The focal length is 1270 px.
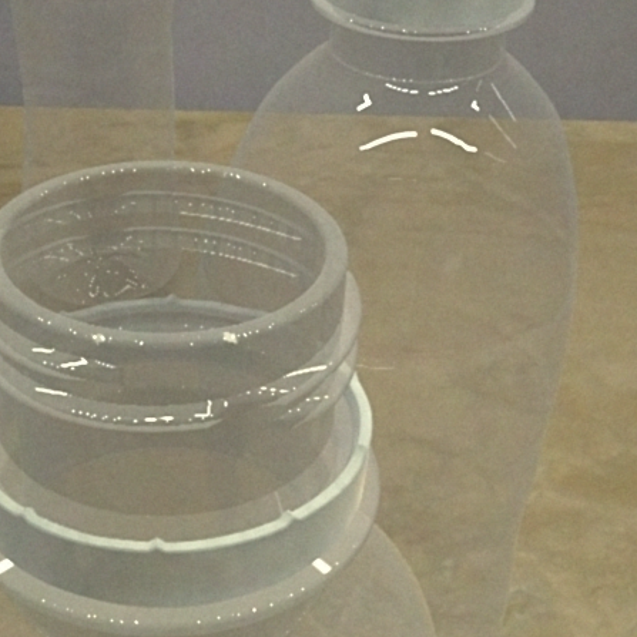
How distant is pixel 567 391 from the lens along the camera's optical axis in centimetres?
43.6

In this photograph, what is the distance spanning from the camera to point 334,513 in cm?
8.7

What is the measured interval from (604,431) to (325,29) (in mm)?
283

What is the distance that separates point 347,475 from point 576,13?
1.870 feet

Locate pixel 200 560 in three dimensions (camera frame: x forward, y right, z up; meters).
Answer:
(0.082, -0.008, -0.016)

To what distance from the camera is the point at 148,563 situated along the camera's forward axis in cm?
8.1

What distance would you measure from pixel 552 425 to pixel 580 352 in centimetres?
4.7

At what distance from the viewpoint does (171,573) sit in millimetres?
82

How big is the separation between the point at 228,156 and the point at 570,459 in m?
0.241

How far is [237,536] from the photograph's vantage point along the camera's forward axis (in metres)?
0.082

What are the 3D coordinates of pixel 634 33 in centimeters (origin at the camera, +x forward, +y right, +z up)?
(63.0, 15.2, 13.6)

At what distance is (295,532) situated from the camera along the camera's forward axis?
0.084m

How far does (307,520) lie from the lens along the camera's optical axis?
3.33 inches

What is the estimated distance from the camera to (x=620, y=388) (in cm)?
44.0

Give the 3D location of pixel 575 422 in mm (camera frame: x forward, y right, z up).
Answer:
(421, 84, -34)

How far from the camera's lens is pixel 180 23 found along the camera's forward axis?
2.023 feet
